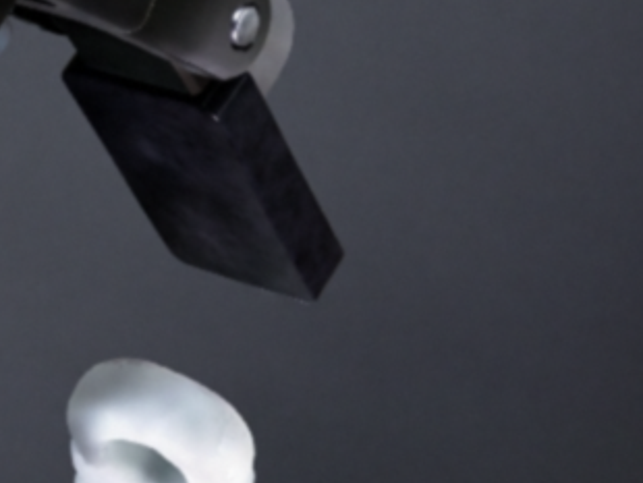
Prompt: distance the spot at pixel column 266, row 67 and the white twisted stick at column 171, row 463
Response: Looks like 0.047 meters.

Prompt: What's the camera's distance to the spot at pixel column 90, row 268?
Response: Close to 0.702 meters.

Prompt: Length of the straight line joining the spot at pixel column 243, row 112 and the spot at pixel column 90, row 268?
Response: Roughly 0.394 meters.

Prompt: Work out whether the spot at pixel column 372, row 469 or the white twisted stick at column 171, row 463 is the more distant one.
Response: Probably the spot at pixel column 372, row 469.

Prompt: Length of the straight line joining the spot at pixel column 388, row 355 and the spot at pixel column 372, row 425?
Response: 0.019 meters

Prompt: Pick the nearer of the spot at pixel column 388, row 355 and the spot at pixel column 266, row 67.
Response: The spot at pixel column 266, row 67 is closer.

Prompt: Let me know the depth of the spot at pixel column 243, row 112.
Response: 0.311 meters or so.

